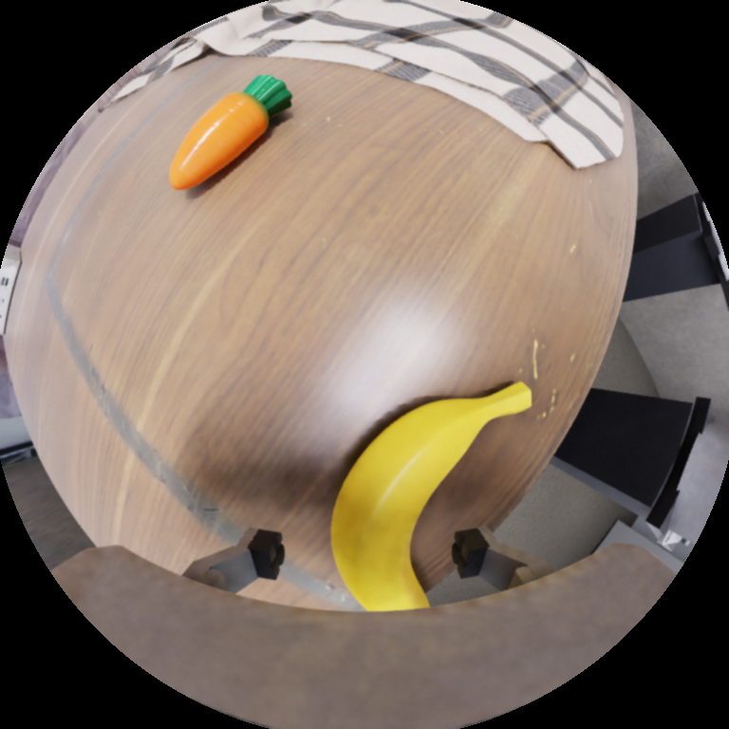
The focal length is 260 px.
The spot at pixel <512, 401> is the target. How far do I shift sideways and vertically to align? Answer in a sentence.
It needs 6.6 cm to the right and 6.4 cm up.
Could you estimate how far the spot at pixel <560, 326> is from the fingertips of the gripper? Tell me briefly.
Something like 15.4 cm.
How far in the gripper's pointing direction does the spot at pixel <204, 271> lie beyond the fingertips? Tell me briefly.
2.5 cm forward.
Where's the spot at pixel <204, 271> relative to the claw, left or right? Answer in a sentence.
I'm going with left.
By how much should the gripper move forward to bring its tips level with the spot at pixel <512, 401>? Tell me briefly.
Approximately 1.0 cm.
